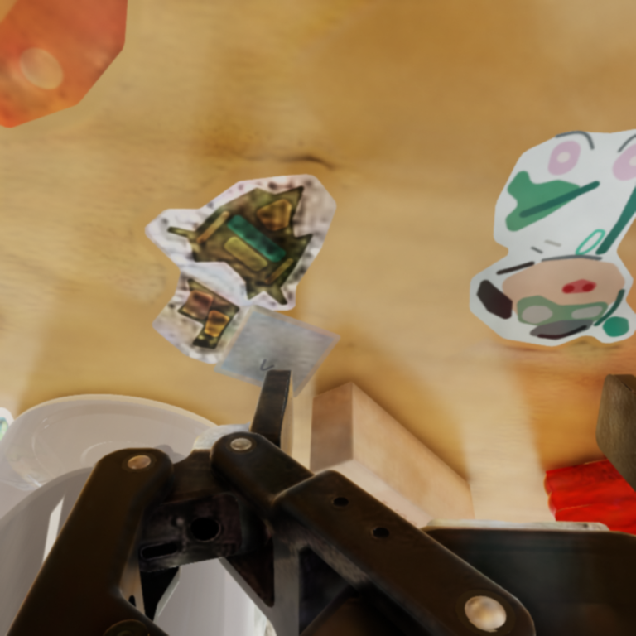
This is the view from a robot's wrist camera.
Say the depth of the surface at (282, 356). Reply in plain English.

In camera coordinates, the surface at (282, 356) has a depth of 0.159 m.

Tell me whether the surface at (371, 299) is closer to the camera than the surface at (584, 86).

No.

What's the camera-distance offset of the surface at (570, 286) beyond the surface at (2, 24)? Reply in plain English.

The range offset of the surface at (570, 286) beyond the surface at (2, 24) is 0.039 m.

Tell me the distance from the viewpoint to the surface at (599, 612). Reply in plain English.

The distance from the camera to the surface at (599, 612) is 0.077 m.

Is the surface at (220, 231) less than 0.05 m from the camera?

No.

